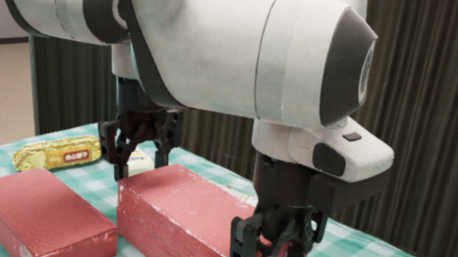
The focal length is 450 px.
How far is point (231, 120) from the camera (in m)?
1.258
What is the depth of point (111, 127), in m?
0.621
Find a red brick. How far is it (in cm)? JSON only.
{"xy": [51, 219], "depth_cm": 61.6}
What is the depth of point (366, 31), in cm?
30.6
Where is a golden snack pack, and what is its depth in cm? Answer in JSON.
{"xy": [22, 161], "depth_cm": 83.4}
